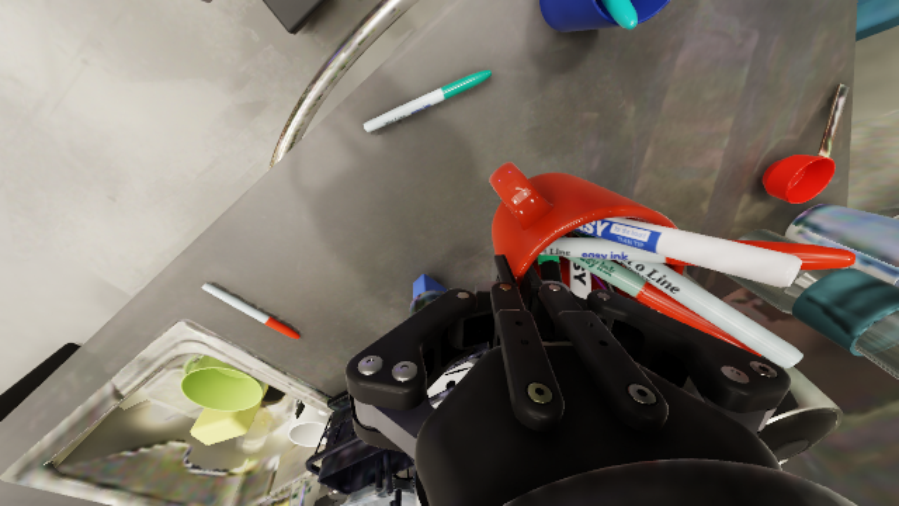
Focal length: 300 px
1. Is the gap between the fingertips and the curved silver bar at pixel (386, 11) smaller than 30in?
yep
